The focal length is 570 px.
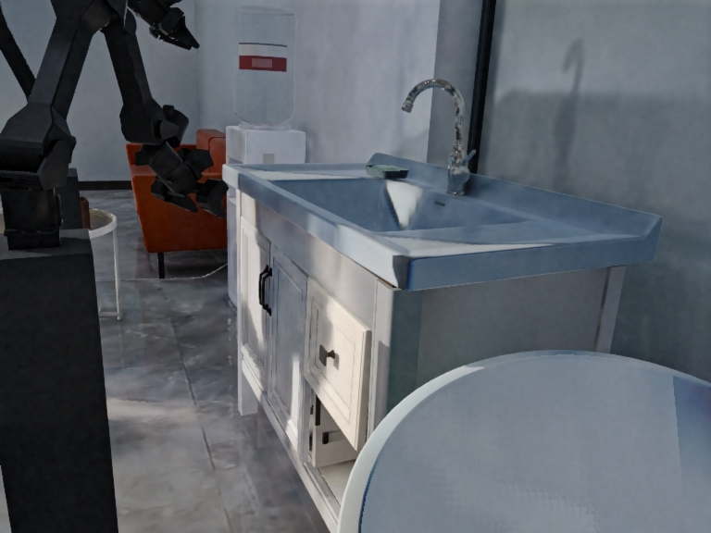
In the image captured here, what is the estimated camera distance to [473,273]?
32.14 inches

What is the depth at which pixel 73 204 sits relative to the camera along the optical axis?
133.4 centimetres

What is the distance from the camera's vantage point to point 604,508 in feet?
2.437

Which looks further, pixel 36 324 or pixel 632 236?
pixel 632 236

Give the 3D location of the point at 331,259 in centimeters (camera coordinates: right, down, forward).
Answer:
(-4.2, -1.2, 101.8)

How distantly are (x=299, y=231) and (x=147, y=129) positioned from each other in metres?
0.346

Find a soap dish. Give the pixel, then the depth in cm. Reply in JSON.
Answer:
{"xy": [400, 173], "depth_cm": 157.2}

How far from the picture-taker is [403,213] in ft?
4.879

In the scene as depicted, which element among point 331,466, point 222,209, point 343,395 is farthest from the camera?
point 331,466

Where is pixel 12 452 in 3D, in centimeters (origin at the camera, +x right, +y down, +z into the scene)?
(-47.4, 25.7, 78.9)

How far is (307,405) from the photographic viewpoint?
1.223 meters

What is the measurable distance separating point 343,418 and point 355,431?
5.3 cm

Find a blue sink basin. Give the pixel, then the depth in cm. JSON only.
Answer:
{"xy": [384, 236], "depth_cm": 93.6}

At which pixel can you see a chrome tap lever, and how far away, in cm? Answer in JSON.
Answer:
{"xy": [461, 171], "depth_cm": 130.4}

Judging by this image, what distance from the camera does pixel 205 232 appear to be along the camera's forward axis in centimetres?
306.6

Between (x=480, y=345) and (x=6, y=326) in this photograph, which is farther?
(x=480, y=345)

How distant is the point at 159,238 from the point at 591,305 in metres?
2.463

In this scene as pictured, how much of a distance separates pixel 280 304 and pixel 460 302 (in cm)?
60.5

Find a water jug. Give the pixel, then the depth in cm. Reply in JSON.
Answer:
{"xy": [264, 72], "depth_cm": 235.2}

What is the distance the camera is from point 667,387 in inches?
29.83

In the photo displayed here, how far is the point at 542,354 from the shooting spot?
29.53 inches
